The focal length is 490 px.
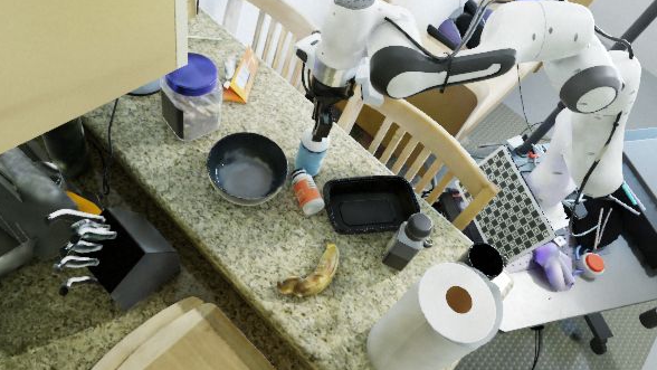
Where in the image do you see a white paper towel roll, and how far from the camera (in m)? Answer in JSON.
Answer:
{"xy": [415, 332], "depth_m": 0.800}

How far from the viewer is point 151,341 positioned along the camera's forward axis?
0.99m

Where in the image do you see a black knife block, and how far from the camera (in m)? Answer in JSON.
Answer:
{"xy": [122, 239], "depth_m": 0.908}

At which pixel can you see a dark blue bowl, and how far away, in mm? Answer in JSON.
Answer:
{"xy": [260, 164], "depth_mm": 1173}

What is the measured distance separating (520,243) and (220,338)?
84.3cm

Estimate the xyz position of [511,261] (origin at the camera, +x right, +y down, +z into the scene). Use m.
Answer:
(0.510, 0.212, 1.385)

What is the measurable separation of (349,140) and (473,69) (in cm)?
50.2

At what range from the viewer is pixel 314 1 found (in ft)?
6.57

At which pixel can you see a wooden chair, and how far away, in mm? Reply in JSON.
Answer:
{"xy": [286, 9], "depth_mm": 1441}

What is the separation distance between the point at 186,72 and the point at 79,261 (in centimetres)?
45.7

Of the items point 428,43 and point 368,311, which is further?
point 428,43

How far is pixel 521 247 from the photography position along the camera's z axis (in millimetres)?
1363

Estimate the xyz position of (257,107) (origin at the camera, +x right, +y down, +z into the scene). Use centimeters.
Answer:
(-18.7, -20.3, 128.5)

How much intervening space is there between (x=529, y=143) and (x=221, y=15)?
1.12 m

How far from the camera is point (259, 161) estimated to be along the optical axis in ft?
3.86

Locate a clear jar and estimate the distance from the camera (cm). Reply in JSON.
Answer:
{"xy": [202, 114], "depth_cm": 112.3}

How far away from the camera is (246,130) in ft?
4.05

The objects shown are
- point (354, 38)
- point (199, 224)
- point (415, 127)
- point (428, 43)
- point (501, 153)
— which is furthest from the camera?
point (428, 43)

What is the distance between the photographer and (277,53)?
154.4 cm

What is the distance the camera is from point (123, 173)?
1.22m

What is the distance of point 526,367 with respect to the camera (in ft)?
6.95

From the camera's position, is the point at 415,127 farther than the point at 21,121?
Yes
